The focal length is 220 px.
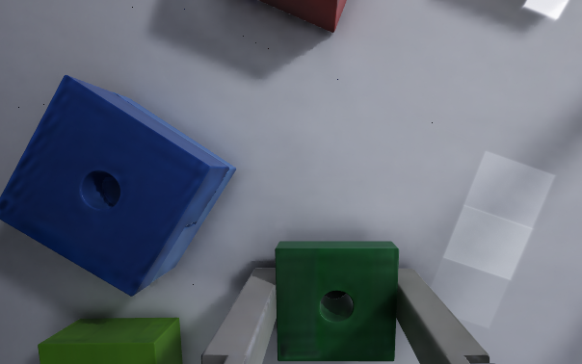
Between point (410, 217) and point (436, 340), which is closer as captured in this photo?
point (436, 340)

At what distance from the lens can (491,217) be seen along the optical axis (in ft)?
0.36

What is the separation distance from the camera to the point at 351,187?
0.12 m

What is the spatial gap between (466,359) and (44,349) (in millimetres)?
191

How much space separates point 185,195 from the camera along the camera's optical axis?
10.3 cm

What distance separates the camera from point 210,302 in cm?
13.8

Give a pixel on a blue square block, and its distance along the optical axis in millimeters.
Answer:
(152, 198), 105 millimeters

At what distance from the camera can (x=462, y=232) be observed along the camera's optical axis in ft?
0.37

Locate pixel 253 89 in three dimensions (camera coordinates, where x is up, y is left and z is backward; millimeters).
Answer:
(50, 17, -128)

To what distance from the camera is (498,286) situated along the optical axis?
0.364 feet

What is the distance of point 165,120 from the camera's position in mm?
136

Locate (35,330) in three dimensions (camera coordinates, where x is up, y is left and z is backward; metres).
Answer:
(-0.090, 0.149, -0.155)

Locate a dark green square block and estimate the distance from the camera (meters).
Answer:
[370,317], 0.102 meters

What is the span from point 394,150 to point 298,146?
0.176 feet

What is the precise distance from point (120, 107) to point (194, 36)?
2.18 inches

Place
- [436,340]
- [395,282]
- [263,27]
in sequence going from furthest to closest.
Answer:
[263,27]
[395,282]
[436,340]

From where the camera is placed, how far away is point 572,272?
0.10 meters

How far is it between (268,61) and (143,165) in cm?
7.9

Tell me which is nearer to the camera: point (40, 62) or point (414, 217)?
point (414, 217)
